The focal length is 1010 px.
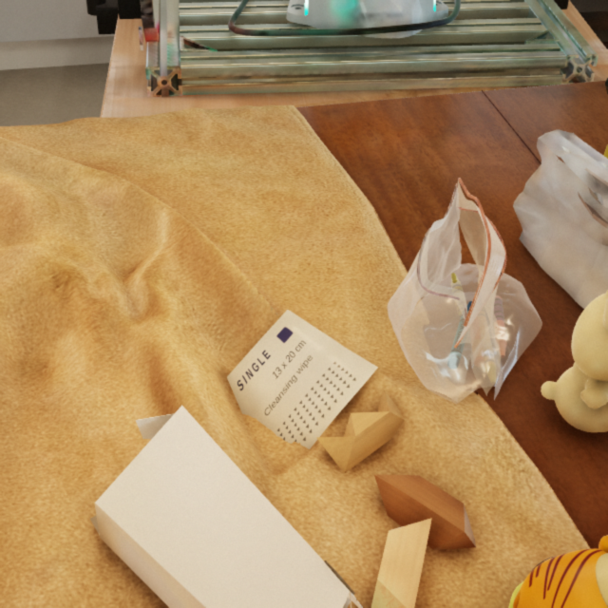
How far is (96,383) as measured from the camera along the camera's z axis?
2.163 ft

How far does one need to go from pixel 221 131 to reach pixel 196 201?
4.65 inches

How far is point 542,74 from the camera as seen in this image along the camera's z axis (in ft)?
3.777

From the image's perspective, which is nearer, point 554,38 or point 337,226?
point 337,226

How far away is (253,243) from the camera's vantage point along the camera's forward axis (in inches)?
31.64

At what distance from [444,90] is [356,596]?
733 millimetres

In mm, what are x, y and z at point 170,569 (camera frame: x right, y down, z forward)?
(-66, 131, 497)

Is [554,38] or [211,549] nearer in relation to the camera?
[211,549]

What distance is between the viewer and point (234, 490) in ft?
1.690

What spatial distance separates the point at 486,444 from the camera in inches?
24.98

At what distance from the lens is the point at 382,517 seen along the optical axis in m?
0.587

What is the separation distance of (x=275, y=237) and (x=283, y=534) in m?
0.364

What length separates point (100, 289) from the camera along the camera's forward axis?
0.719m

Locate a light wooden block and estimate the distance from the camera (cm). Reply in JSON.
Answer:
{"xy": [400, 543], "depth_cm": 54.4}

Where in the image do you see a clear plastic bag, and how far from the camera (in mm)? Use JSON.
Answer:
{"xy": [446, 340], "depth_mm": 653}

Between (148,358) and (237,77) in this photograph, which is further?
(237,77)

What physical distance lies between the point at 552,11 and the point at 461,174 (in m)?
0.442

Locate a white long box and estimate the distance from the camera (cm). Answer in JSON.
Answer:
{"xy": [207, 542], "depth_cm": 50.1}

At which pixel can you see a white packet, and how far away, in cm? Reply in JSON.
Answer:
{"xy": [297, 377], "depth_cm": 66.0}

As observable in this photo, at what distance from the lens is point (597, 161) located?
751 millimetres

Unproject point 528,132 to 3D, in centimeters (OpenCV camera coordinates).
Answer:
(21.7, -16.6, 97.3)
